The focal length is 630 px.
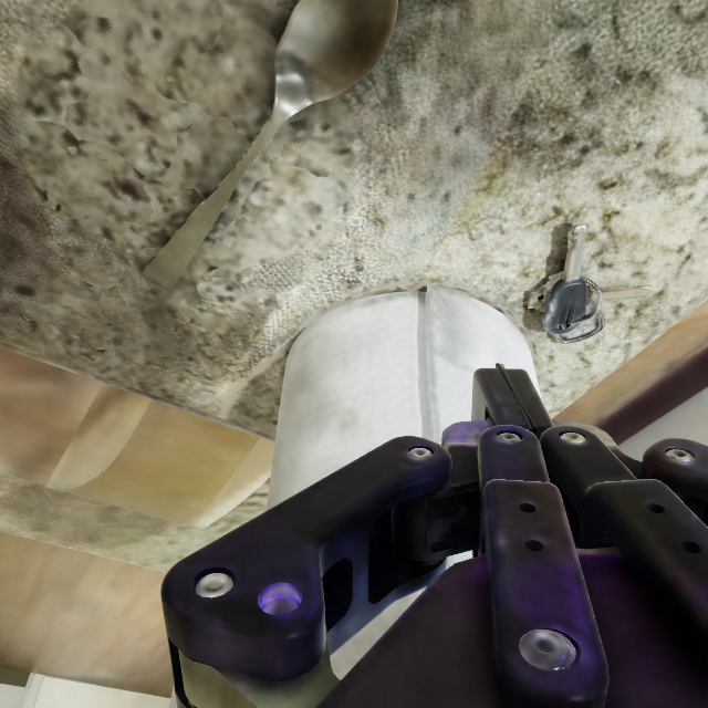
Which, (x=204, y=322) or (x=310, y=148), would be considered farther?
(x=204, y=322)

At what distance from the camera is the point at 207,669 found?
84 millimetres

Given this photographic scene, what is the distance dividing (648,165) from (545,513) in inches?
8.27

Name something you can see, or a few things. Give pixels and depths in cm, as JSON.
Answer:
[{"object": "metal spoon", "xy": [342, 53], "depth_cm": 21.8}, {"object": "keys", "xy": [573, 322], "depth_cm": 30.3}]

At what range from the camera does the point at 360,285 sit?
302mm

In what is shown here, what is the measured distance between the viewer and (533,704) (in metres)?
0.066

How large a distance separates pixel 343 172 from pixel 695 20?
135mm

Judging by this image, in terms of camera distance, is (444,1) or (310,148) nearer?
(444,1)

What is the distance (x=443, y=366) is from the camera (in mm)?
268

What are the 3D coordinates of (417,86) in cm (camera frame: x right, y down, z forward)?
(2.4, -9.9, 23.3)

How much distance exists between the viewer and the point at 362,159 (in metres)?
0.254

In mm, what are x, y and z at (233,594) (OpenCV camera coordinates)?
(-16, 32, 84)

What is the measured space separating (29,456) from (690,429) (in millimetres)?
1598

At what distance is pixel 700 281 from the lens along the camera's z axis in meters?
0.296

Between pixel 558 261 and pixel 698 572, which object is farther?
pixel 558 261

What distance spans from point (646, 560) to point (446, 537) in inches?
1.63

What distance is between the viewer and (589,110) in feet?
0.780

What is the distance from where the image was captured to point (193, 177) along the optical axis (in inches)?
10.29
